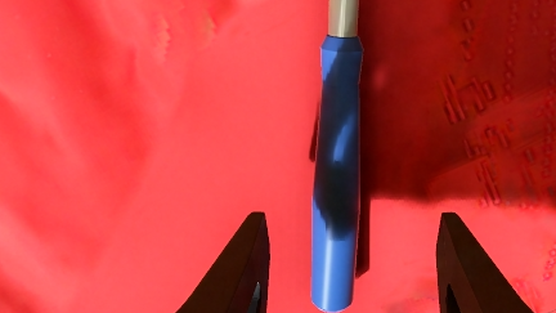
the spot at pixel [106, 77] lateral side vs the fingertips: Left.
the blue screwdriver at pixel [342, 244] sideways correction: Left: 0.1 inches.
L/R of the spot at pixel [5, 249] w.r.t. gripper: Left.
